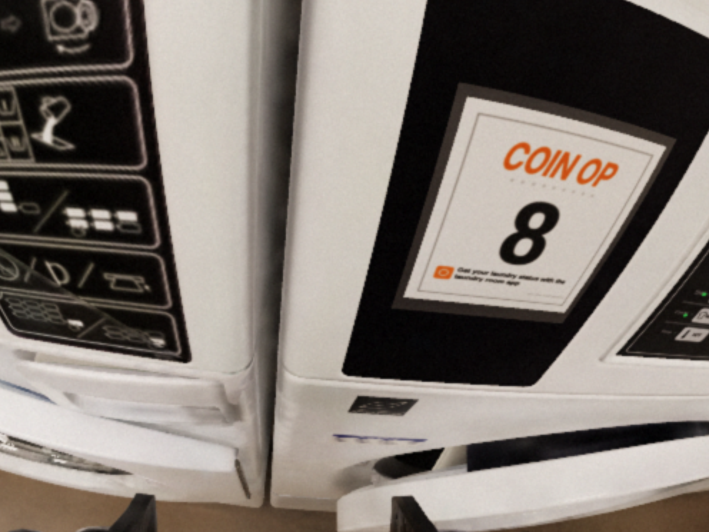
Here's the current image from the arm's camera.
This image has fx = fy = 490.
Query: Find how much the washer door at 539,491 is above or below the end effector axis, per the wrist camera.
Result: 6.4 centimeters down
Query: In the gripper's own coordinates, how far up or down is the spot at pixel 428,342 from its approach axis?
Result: 6.2 centimeters up
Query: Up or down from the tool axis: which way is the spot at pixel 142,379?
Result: Up
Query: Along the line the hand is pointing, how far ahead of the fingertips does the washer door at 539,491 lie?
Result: 14.8 centimeters
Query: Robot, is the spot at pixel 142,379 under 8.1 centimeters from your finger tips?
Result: No
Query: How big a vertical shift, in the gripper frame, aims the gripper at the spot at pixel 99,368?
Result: 4.2 centimeters up
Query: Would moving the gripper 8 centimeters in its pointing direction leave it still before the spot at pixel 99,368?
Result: Yes
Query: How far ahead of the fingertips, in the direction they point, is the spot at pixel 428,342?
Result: 3.7 centimeters
